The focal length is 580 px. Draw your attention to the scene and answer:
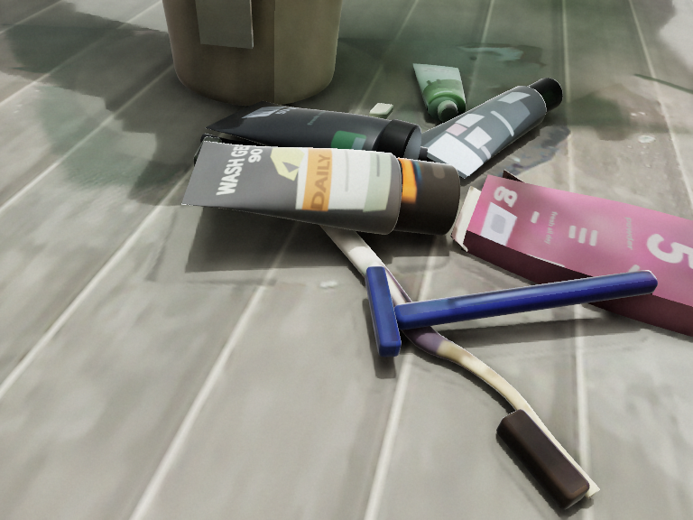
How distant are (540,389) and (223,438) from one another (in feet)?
0.375

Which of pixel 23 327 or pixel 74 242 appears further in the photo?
pixel 74 242

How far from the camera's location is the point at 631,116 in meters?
0.380

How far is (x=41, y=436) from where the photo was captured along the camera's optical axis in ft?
0.606

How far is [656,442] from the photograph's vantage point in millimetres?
200

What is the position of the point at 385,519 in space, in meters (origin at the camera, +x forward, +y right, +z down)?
(0.173, 0.012, 0.078)

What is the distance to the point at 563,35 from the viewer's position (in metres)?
0.479

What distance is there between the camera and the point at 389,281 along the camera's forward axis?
0.236m

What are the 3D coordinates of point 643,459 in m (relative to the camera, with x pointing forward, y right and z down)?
(0.195, 0.100, 0.067)

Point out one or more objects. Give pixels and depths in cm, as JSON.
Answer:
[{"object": "beige toothbrush", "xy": [540, 455], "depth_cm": 18.2}, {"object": "wash gel tube", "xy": [295, 176], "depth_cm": 23.9}, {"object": "blue razor", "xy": [501, 300], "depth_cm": 21.8}]

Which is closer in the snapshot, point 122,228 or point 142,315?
point 142,315

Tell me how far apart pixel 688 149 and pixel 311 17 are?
0.786ft

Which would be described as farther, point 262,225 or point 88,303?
point 262,225

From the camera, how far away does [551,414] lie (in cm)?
20.5

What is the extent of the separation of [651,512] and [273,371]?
13.1 cm

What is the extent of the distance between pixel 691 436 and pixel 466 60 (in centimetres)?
30.9

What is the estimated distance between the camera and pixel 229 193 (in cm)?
23.3

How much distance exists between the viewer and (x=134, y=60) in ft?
1.268
